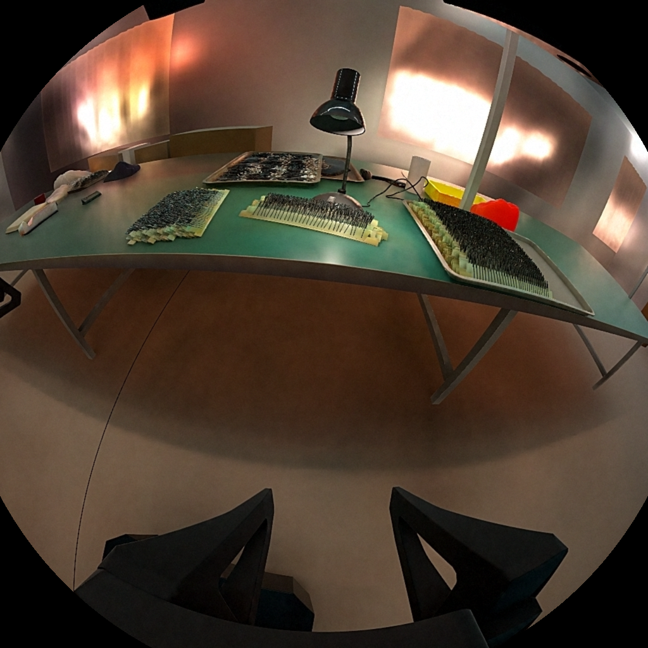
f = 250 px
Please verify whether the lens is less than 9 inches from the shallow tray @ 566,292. no
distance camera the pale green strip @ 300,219 20.0 inches
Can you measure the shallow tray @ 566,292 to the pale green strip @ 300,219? 32.2 inches
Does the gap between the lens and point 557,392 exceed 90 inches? no
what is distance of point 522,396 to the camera 44.4 inches
